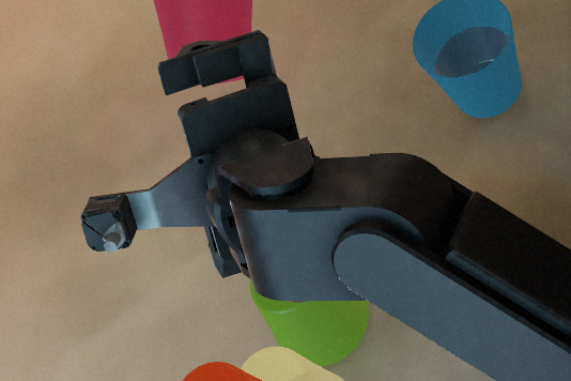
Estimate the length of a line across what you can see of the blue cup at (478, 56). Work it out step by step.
Real size ~ 7.4 cm
Opposite edges: (421, 66), (516, 50)
Apparent size = sqrt((516 - 421)**2 + (66 - 50)**2) = 96 px
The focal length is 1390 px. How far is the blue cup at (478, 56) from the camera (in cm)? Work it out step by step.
Depth = focal length * real size / apparent size = 1390 * 7.4 / 96 = 107.1 cm
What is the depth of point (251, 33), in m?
0.83
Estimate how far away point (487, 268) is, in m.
0.70
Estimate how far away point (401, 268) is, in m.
0.70
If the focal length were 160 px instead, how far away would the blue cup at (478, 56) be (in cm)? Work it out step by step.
Depth = focal length * real size / apparent size = 160 * 7.4 / 96 = 12.3 cm
